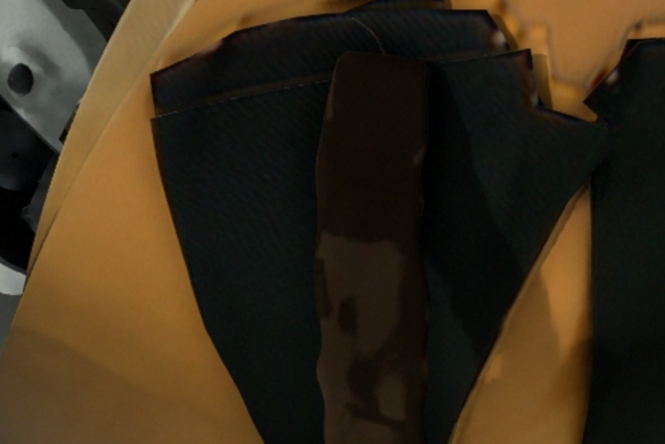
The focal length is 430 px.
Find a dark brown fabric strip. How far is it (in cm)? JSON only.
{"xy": [384, 117], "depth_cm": 9.4}
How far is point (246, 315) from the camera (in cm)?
12.8
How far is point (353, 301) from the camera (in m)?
0.092
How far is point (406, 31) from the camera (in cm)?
9.7
